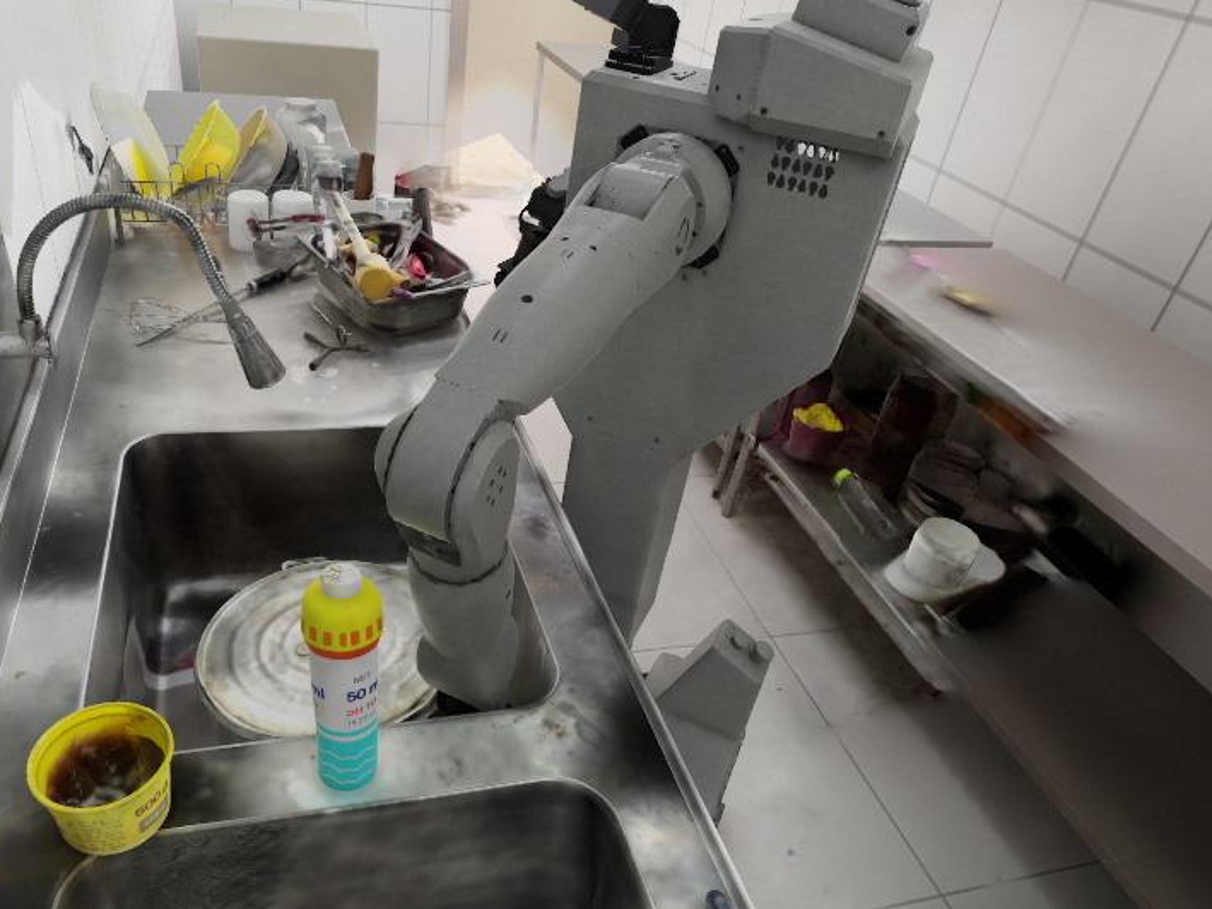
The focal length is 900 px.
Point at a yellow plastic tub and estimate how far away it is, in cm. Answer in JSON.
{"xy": [122, 805], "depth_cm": 78.0}
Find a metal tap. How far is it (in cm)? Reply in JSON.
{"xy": [29, 342], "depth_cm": 95.4}
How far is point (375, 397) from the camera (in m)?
1.553
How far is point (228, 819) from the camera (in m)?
0.873
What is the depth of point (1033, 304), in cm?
228.7
